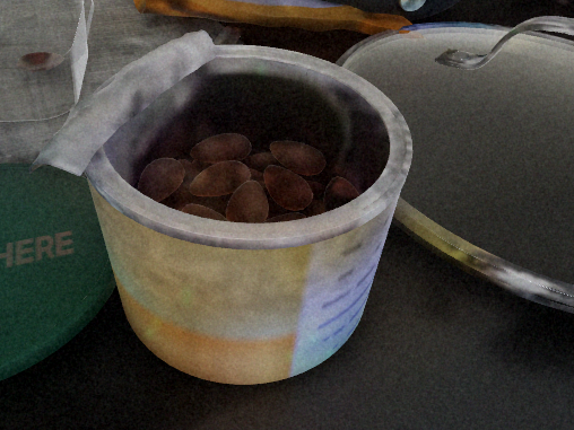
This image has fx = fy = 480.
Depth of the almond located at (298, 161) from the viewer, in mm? 155 millimeters.
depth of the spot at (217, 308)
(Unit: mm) 110 millimeters.
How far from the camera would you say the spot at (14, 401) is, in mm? 130 millimeters.
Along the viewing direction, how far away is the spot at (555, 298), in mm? 149 millimeters.
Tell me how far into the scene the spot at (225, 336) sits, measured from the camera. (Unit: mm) 118 millimeters.
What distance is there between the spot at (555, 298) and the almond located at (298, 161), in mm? 92 millimeters.
